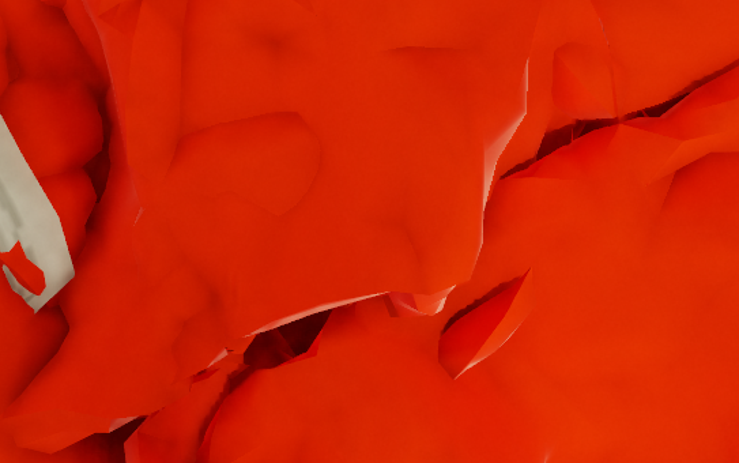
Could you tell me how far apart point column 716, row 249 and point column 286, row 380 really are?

roughly 4cm

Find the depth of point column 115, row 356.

12cm or so.

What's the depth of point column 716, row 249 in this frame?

The depth is 13cm.

